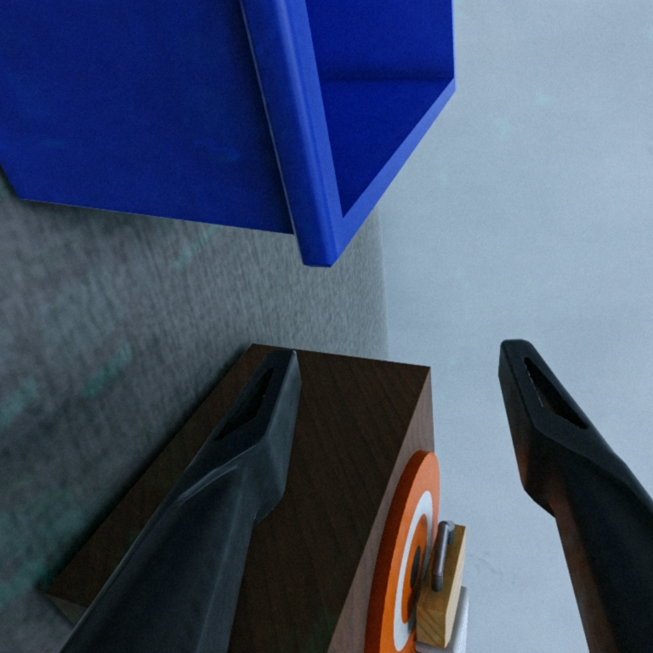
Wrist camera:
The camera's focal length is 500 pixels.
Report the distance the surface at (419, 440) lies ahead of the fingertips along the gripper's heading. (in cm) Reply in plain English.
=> The forward offset of the surface at (419, 440) from the gripper's fingertips along the tool axis is 2.3 cm.
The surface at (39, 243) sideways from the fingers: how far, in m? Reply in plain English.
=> To line the gripper up with the surface at (39, 243), it needs to move 0.070 m left.
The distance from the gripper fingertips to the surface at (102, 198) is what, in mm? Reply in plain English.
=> The straight-line distance between the gripper tips and the surface at (102, 198) is 58 mm.
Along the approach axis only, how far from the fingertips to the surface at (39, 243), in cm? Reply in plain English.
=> Only counting the approach direction, the surface at (39, 243) is forward of the fingertip plane by 1.3 cm.
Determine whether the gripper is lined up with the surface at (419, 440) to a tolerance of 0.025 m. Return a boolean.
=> false
